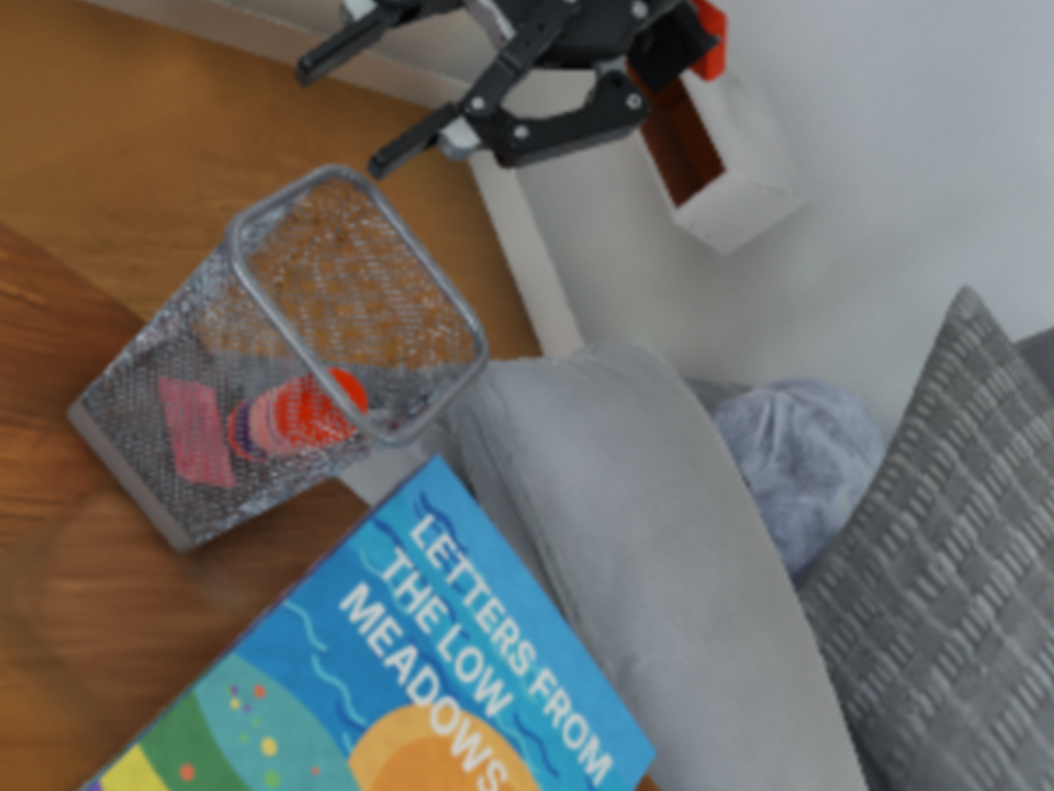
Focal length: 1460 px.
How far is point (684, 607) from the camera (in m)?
1.224
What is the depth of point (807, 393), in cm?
204.5
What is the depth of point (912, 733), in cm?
169.3
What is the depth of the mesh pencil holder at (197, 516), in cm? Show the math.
Actual span ≈ 14.8 cm
Edges: (126, 488), (425, 248)
Span in pixels = sqrt((425 - 126)^2 + (488 - 248)^2) = 383 px
Depth = focal length * actual span / span in pixels = 1460 * 14.8 / 383 = 56.4 cm
